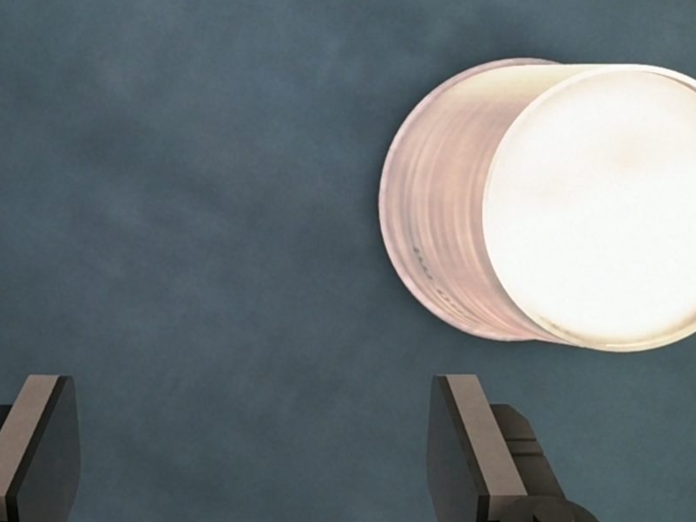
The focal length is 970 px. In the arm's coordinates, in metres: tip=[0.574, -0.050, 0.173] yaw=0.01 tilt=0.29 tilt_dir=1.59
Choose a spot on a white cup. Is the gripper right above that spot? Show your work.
White cup: at (620, 180)
Spot straight below the gripper: (261, 334)
Gap right in the picture ≈ 0.069 m
Gap up in the picture ≈ 0.041 m
Picture right, in the arm's axes = (cos(yaw), sin(yaw)) = (cos(0.01), sin(0.01)) = (1.000, 0.010)
Picture up, in the arm's axes = (-sin(yaw), cos(yaw)) = (-0.010, 1.000)
Move = gap right × picture right + gap up × picture up = 0.069 × (1.000, 0.010) + 0.041 × (-0.010, 1.000) = (0.069, 0.042) m
Target = tip + move = (0.574, -0.050) + (0.069, 0.042) = (0.643, -0.008) m
Length of the move = √(0.069² + 0.042²) = 0.081 m
Lined up (within 0.02 m)? 0.081 ≥ 0.02, so no
